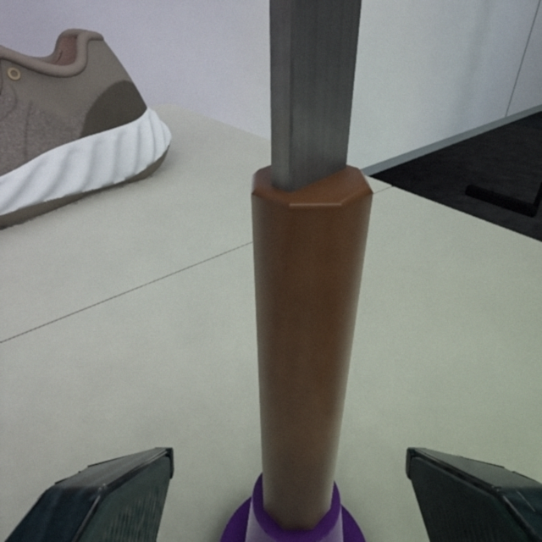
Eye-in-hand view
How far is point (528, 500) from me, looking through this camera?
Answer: 49 millimeters
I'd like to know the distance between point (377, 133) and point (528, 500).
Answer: 1039 millimeters
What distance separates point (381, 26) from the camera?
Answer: 856 millimeters
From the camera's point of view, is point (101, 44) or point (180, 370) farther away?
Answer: Point (101, 44)
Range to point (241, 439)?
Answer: 167 millimeters
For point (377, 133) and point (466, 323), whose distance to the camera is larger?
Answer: Point (377, 133)
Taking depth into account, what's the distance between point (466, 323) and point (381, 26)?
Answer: 834 millimeters
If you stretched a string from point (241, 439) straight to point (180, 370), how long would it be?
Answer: 48 millimeters
